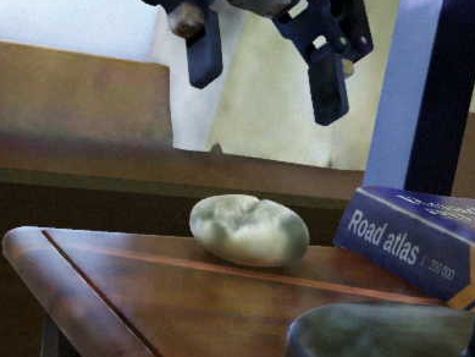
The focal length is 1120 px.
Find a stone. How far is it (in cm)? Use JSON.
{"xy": [238, 229], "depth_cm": 53.4}
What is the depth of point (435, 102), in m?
1.039
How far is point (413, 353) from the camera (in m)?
0.372
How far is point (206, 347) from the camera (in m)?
0.417
